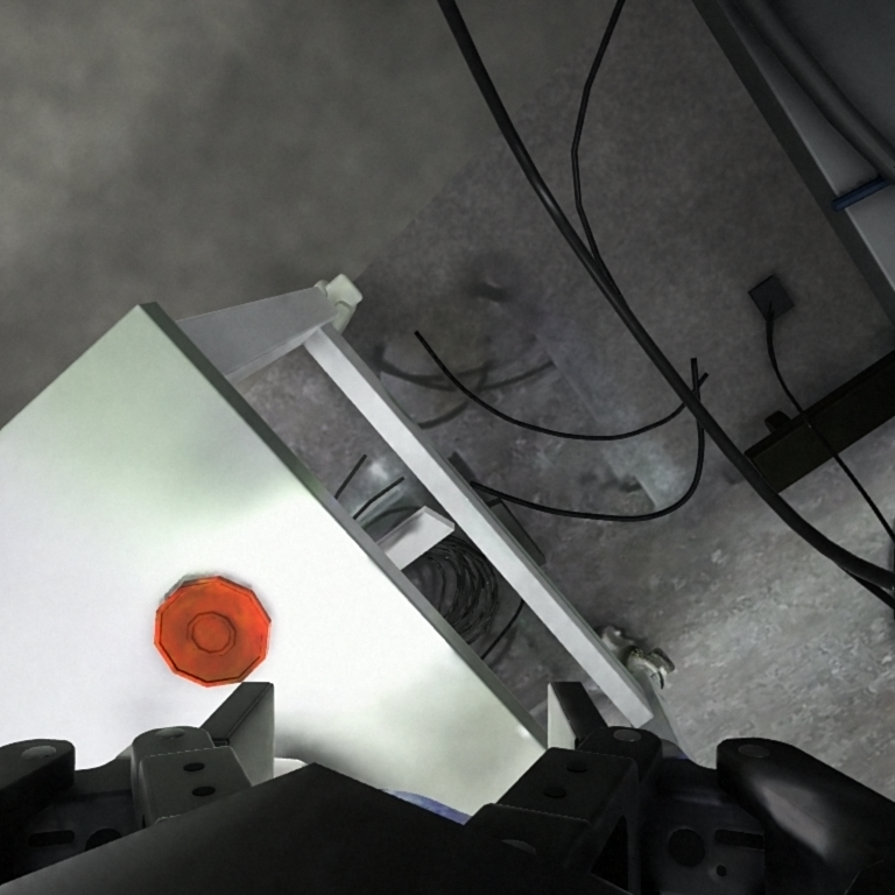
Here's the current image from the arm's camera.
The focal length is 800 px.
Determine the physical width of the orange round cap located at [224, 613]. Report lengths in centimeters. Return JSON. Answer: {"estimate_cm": 6.6}
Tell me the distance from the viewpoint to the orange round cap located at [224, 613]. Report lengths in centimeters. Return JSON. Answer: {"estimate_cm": 43.1}
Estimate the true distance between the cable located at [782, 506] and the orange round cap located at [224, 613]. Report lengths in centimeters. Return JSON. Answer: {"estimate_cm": 41.8}
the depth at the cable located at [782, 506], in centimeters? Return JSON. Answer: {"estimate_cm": 60.9}
